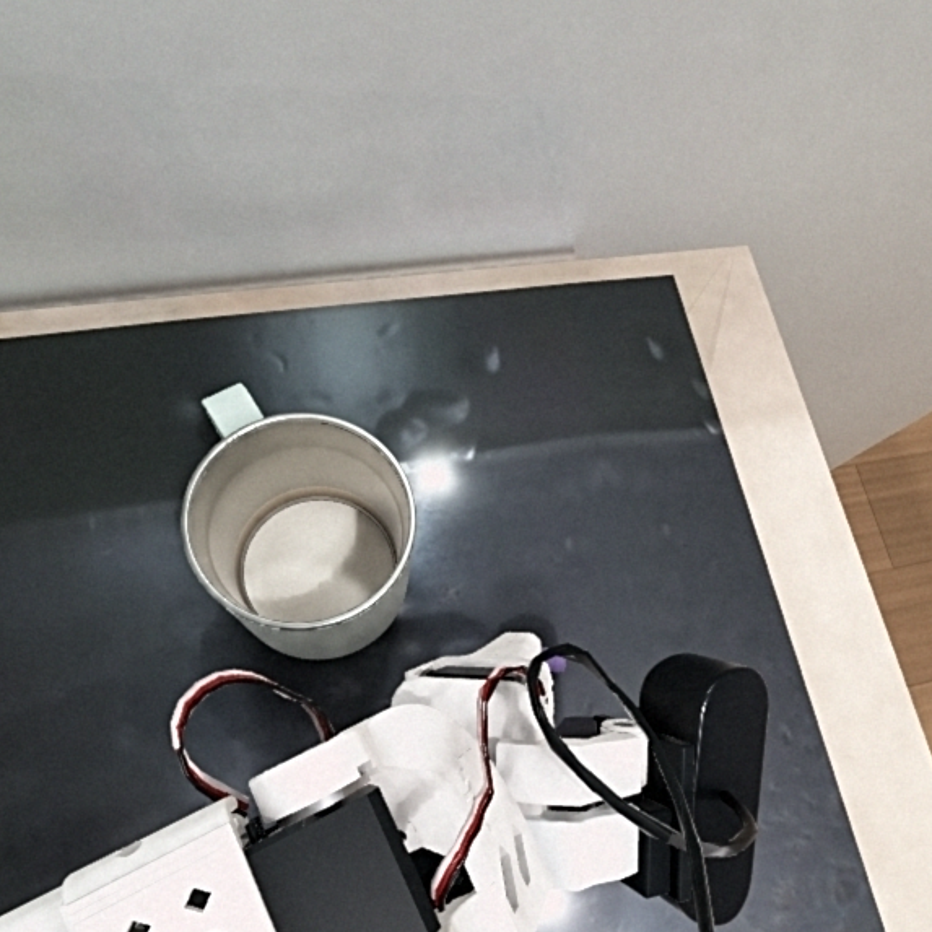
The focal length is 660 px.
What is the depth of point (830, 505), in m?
0.396
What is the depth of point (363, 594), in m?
0.328
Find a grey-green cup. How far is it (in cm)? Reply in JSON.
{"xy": [309, 488], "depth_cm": 32.5}
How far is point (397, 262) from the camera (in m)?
0.379
